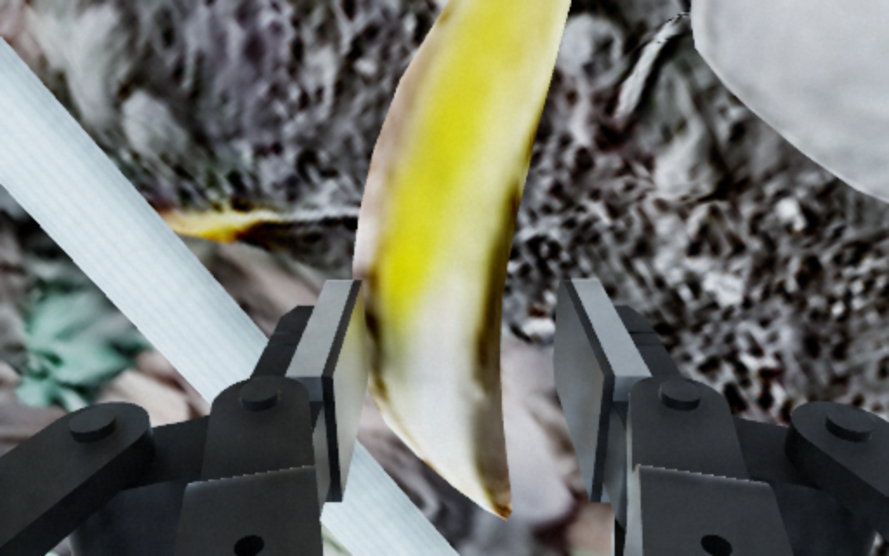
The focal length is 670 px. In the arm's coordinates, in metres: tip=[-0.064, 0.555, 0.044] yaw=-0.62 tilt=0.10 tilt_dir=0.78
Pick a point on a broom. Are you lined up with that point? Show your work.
Broom: pixel (44, 167)
Where the gripper would land: (448, 217)
Gap right in the image ≈ -0.104 m
Gap up in the image ≈ 0.024 m
Image right, in the arm's axes = (cos(yaw), sin(yaw)) = (cos(-0.62), sin(-0.62)) = (0.814, -0.581)
Image up, in the arm's axes = (-sin(yaw), cos(yaw)) = (0.581, 0.814)
Move = gap right * image right + gap up * image up = -0.104 * (0.814, -0.581) + 0.024 * (0.581, 0.814) = (-0.071, 0.080) m
Goal = tip + move = (-0.064, 0.555) + (-0.071, 0.080) = (-0.135, 0.635) m
Distance to move = sqrt((-0.071)^2 + 0.080^2) = 0.107 m
Lined up (within 0.02 m)? 0.107 >= 0.02, so no
